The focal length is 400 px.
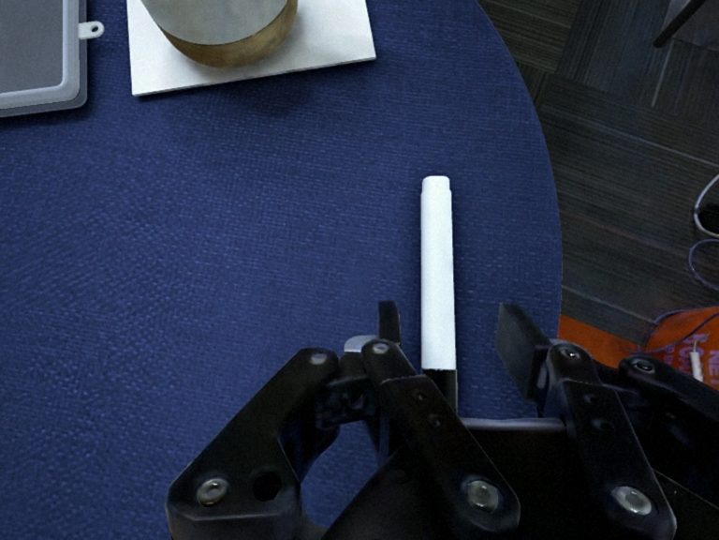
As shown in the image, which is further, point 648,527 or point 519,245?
point 519,245

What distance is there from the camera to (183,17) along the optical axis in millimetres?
198

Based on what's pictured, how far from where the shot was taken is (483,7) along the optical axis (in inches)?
43.76

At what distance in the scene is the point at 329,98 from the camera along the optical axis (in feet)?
0.825

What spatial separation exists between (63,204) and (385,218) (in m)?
0.196

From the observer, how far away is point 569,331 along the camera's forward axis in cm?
93.8

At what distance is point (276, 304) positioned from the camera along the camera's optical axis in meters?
0.228

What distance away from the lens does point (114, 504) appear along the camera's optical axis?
21.1 cm

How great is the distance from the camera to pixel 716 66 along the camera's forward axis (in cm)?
105.9

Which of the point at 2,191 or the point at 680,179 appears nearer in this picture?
the point at 2,191

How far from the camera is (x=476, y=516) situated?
64 mm

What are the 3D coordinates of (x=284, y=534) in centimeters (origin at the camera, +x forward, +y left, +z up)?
(7.1, 1.4, -4.7)

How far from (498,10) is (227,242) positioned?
3.985 ft

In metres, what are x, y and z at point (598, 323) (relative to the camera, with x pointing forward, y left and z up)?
(0.940, -0.566, -0.127)

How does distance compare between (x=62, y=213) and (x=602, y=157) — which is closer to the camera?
(x=62, y=213)

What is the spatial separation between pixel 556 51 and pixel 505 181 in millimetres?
1095

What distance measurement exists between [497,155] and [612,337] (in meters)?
0.889
